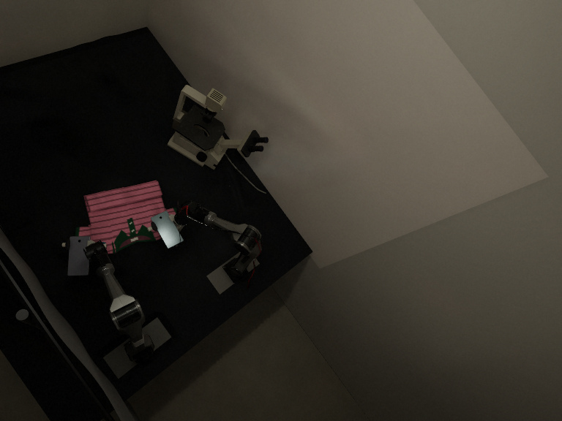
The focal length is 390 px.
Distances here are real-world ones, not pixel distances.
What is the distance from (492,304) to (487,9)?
953 mm

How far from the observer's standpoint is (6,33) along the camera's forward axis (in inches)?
62.92

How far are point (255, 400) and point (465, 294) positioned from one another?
1.539 meters

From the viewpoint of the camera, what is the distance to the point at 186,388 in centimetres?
226.8

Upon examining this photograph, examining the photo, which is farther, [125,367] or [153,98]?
[153,98]

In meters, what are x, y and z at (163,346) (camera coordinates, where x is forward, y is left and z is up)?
(1.646, 0.496, -0.576)

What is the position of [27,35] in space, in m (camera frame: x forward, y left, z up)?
(1.672, 1.088, 0.752)

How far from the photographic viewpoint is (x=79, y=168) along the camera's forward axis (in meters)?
1.722

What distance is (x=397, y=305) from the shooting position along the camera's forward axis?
176.3 centimetres

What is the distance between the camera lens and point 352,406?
8.628 feet

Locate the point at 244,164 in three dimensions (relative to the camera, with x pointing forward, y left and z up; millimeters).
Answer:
(2059, 191, 242)

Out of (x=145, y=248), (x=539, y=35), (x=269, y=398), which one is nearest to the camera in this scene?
(x=539, y=35)

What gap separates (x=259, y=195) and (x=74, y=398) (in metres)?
1.174

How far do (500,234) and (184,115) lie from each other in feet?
4.515

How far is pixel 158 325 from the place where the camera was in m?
1.656

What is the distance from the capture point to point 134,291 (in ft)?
5.406

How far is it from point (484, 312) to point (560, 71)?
87.3 centimetres

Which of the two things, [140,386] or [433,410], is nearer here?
[140,386]

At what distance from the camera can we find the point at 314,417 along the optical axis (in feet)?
8.216

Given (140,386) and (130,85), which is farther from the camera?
(130,85)

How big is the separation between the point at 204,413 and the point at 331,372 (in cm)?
87.7

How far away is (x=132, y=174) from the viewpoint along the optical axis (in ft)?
5.927

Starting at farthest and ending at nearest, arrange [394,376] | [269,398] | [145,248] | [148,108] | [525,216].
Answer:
1. [269,398]
2. [394,376]
3. [148,108]
4. [145,248]
5. [525,216]
